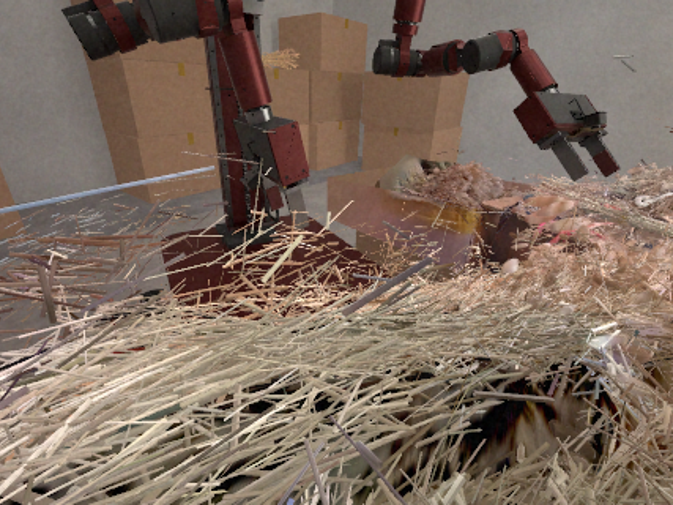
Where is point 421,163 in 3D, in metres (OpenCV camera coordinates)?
(0.271, -0.286, 1.096)

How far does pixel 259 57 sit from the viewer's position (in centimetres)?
42.6

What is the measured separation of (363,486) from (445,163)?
3.312 feet

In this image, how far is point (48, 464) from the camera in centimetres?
15.3

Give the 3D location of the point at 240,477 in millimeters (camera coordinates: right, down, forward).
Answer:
(-57, 132, 196)

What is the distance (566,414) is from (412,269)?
0.200m

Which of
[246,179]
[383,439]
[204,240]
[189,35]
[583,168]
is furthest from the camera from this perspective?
[204,240]

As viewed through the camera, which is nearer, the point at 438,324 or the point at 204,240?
the point at 438,324

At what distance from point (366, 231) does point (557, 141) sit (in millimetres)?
674

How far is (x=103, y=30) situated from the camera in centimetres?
54.4

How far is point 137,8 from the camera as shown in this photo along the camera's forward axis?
1.632ft

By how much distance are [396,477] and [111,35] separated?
2.435 feet

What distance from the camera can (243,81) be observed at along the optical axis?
426 mm

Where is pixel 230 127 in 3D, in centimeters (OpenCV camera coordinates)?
(-30.4, -36.0, 95.6)

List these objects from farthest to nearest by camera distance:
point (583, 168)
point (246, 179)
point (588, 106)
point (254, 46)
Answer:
point (588, 106)
point (583, 168)
point (246, 179)
point (254, 46)

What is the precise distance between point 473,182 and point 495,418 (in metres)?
0.807

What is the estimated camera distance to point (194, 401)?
20.1 cm

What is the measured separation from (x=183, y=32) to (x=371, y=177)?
3.578 ft

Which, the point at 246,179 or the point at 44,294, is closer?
the point at 44,294

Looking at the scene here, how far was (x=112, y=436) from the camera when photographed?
0.621 feet

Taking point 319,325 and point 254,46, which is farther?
point 254,46

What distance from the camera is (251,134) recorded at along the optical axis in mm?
471

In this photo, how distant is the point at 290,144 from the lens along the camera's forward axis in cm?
42.9
